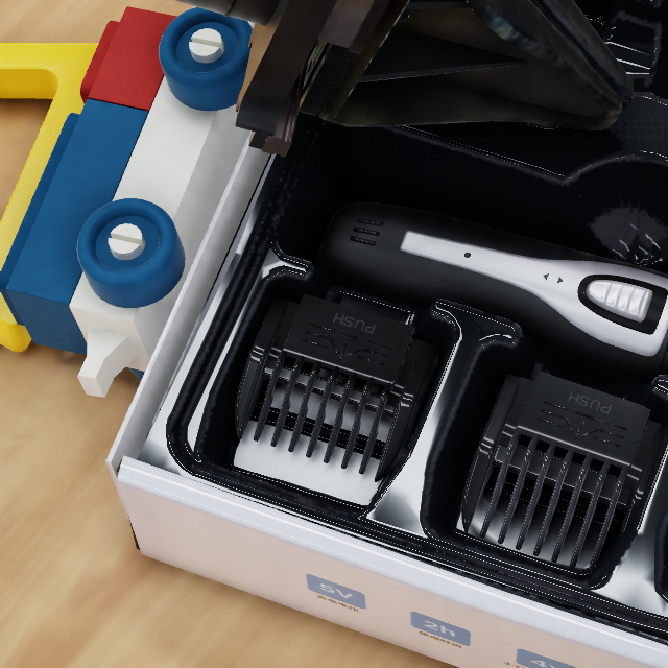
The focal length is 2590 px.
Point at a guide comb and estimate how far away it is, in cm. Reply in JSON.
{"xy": [294, 335], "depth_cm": 69.5}
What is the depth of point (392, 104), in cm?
68.5
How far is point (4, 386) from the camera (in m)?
0.742
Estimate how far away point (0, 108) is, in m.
0.783
